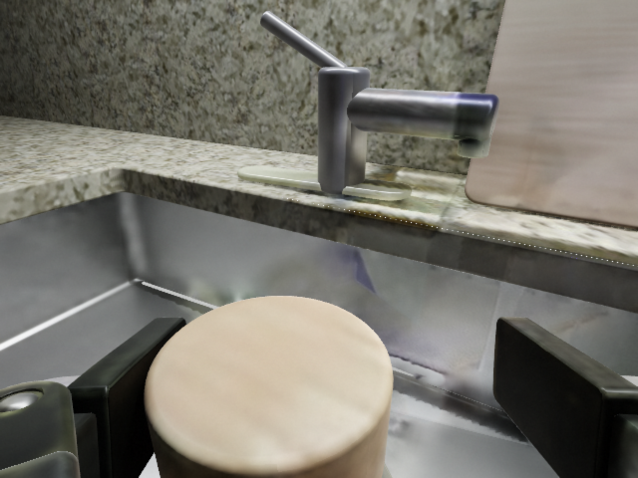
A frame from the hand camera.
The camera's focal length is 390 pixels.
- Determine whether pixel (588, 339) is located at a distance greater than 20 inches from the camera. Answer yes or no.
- No.
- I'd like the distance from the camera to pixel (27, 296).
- ~17.2 inches.
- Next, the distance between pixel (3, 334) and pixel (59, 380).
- ~18.5 inches.
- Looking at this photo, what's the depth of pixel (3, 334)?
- ~16.6 inches.
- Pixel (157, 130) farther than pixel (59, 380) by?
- ~24.2 inches.
